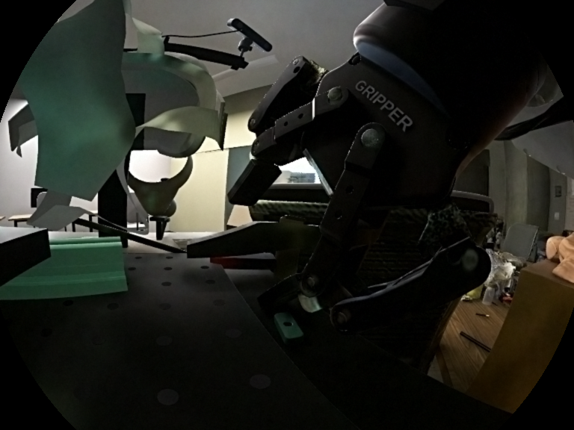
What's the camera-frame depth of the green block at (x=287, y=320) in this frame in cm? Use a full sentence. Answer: From the viewpoint of this photo, the green block at (x=287, y=320) is 9.1 centimetres away.
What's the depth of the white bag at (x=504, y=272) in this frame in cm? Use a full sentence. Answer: From the viewpoint of this photo, the white bag at (x=504, y=272) is 52.1 centimetres away.
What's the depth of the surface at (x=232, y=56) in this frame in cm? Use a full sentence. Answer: From the viewpoint of this photo, the surface at (x=232, y=56) is 45.0 centimetres away.
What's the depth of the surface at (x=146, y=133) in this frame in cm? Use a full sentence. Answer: From the viewpoint of this photo, the surface at (x=146, y=133) is 18.7 centimetres away.
